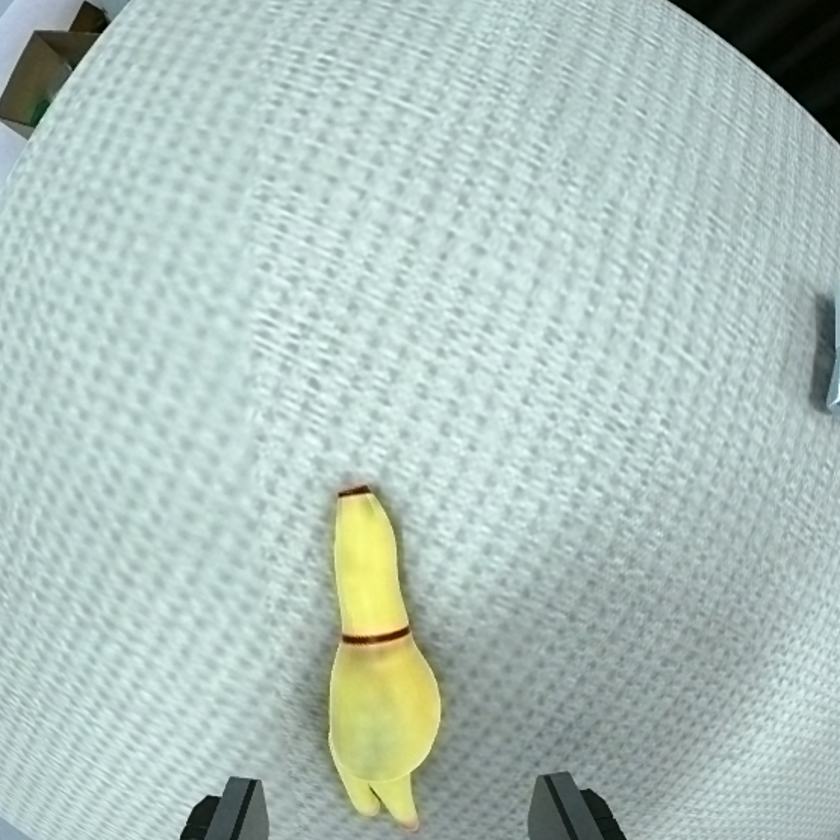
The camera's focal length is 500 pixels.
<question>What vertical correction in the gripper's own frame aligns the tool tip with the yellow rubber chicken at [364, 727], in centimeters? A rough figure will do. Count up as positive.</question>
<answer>-1</answer>
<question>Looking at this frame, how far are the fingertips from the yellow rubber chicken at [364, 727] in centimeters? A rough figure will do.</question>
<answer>5</answer>
